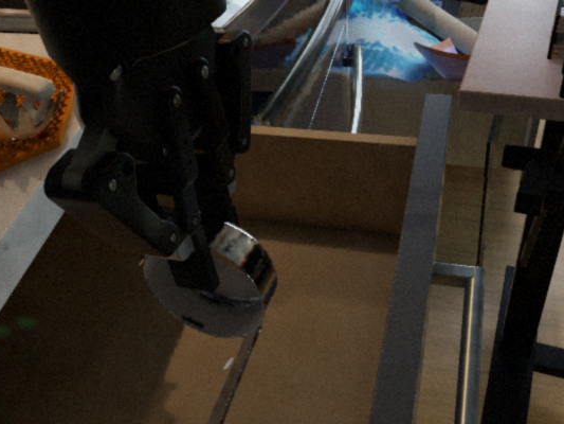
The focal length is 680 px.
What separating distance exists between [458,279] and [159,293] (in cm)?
21.6

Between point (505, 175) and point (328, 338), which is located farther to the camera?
point (505, 175)

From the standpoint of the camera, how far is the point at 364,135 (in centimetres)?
59.1

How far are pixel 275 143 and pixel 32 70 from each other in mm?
217

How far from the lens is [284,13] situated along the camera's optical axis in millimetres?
889

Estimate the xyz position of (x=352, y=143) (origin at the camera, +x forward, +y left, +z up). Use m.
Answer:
(0.588, -0.061, 0.059)

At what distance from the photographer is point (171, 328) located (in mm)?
600

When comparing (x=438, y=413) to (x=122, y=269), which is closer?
(x=122, y=269)

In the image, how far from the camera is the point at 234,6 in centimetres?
62.3

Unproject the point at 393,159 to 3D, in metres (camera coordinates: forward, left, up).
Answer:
(0.590, -0.096, 0.045)

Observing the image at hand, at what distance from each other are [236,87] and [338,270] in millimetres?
332

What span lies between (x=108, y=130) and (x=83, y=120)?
0.011 metres

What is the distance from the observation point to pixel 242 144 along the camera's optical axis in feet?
1.090

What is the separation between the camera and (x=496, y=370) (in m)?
1.190

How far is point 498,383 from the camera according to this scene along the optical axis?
117.3cm

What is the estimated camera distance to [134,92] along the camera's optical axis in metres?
0.252

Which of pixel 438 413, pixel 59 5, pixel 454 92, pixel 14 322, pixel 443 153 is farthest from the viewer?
pixel 454 92
